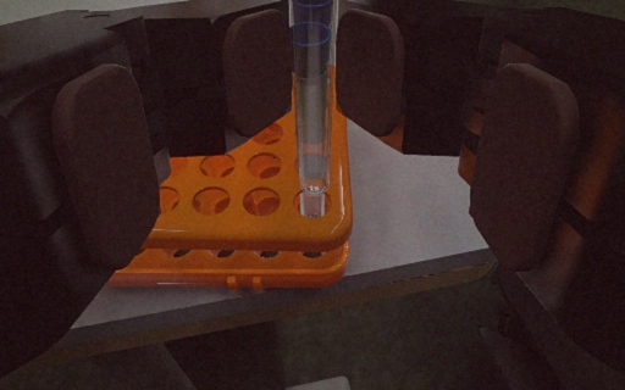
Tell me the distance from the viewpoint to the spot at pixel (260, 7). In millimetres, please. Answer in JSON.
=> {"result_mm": 113}
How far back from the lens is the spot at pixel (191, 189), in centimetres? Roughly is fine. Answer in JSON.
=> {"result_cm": 20}
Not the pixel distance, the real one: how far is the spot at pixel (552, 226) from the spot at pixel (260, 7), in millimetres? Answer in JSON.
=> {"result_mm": 87}
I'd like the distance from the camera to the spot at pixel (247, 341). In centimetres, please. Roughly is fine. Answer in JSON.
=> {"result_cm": 80}
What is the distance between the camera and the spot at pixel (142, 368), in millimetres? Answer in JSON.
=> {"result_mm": 446}
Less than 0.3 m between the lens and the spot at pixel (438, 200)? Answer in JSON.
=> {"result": true}
